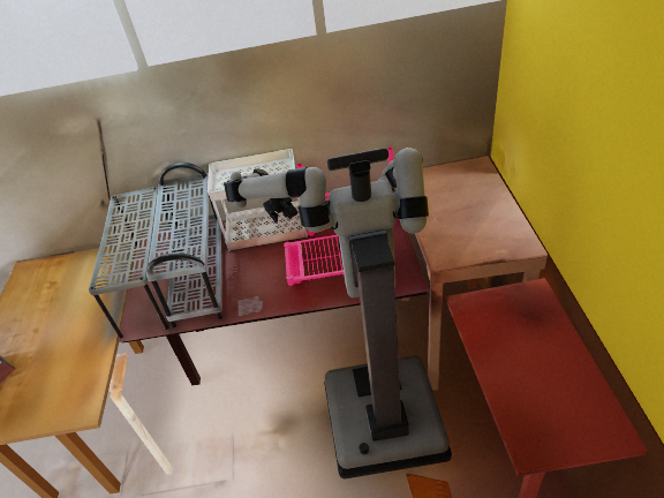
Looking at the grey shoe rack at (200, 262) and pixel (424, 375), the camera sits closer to the grey shoe rack at (200, 262).
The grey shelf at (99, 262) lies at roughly 6.7 feet from the camera.
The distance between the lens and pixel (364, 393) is 8.1 feet.
